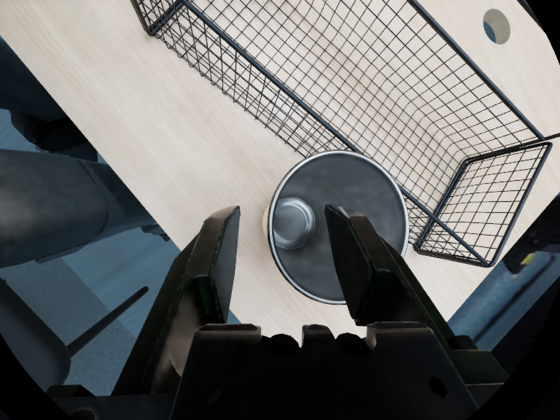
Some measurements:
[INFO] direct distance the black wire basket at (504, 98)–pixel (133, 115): 35 cm
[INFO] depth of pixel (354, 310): 7 cm
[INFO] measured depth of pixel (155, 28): 20 cm
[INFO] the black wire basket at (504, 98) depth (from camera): 20 cm
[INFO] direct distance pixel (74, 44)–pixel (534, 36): 59 cm
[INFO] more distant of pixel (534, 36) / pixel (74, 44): Pixel (534, 36)
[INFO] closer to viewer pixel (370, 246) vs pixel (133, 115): Pixel (370, 246)
